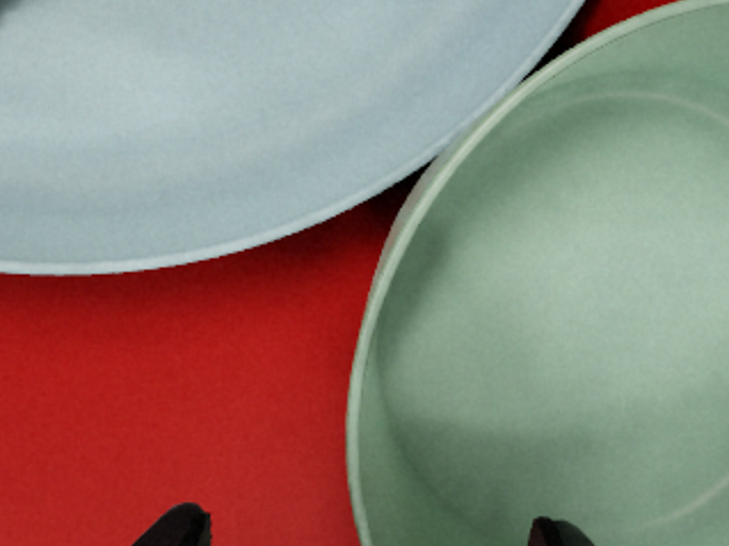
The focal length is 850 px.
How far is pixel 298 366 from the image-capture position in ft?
0.532

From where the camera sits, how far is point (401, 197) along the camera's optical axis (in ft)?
0.516

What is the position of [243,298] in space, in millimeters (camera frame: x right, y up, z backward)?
(-22, -4, -157)

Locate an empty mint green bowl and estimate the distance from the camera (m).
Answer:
(579, 334), 0.168 m

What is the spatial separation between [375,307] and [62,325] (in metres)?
0.069

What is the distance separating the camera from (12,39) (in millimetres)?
136

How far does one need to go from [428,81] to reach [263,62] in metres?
0.028

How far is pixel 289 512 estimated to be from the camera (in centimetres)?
16.9

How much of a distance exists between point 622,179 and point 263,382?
0.256 feet

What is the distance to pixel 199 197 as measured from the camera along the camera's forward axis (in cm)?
14.1

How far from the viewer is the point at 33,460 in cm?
15.7

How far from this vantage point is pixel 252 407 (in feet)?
0.533

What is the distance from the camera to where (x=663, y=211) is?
0.540ft

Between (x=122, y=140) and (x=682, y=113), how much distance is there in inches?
4.04

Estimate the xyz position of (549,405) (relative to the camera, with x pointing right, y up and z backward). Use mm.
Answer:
(37, -26, -171)
